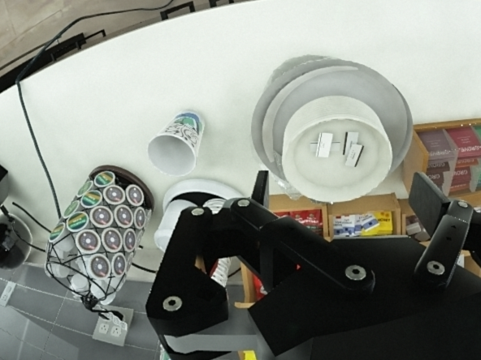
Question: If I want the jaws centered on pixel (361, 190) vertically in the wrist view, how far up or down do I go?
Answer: 4.7 inches down

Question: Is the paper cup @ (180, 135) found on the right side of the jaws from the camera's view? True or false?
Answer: false

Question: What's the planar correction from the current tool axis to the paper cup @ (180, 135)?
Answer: 7.6 inches left, then 1.8 inches down

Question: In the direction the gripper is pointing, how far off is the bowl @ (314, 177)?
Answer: 8.6 inches

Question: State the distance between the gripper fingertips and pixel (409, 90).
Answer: 14.7 inches

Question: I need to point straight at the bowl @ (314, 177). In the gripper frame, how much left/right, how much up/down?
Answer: 0.3 inches right, then 4.1 inches down

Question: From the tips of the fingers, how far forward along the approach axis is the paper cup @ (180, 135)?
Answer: 9.4 inches

